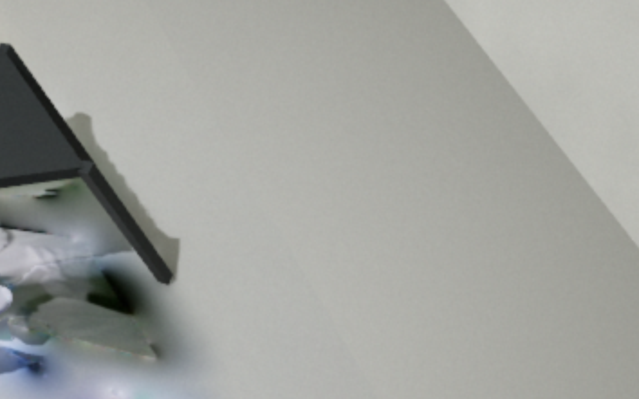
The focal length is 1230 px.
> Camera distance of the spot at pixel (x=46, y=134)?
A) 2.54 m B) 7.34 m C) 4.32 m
A
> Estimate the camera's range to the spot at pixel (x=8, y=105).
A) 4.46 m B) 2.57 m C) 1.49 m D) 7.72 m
B
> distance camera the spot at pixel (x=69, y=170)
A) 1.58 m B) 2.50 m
B
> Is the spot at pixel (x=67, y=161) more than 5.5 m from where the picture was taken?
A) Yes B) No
B
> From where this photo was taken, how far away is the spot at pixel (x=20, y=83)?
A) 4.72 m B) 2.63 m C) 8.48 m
B
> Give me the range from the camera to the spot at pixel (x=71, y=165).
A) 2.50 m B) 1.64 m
A
